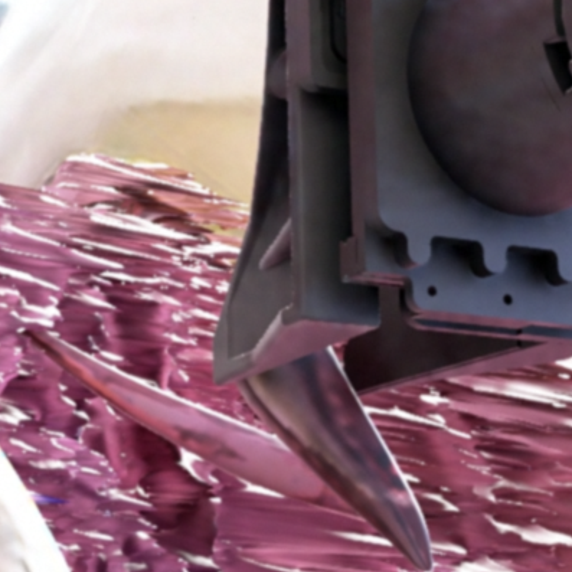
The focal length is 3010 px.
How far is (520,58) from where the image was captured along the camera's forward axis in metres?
0.618

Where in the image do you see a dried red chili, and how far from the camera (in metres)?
(166, 415), 0.850 metres

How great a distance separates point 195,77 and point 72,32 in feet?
0.266

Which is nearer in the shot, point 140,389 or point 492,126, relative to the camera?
point 492,126

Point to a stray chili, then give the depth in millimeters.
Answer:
(311,414), 717 millimeters

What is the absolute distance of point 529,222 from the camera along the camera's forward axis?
66.2 centimetres

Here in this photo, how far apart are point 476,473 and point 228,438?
16.4cm

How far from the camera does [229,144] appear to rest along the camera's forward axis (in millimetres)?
1076

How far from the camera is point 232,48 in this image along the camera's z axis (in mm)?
1056

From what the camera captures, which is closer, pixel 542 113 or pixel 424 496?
pixel 542 113

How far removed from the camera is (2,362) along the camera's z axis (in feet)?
2.765

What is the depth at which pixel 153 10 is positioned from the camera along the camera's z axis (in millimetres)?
1049

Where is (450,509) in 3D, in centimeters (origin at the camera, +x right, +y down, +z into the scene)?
(5.4, 7.3, 98.8)

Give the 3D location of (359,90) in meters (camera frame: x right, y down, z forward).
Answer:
(0.016, -0.042, 0.653)

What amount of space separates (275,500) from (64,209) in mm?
113

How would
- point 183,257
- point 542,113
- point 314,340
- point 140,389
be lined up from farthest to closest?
1. point 183,257
2. point 140,389
3. point 314,340
4. point 542,113

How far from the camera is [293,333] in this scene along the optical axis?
26.36 inches

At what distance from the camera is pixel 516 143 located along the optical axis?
24.83 inches
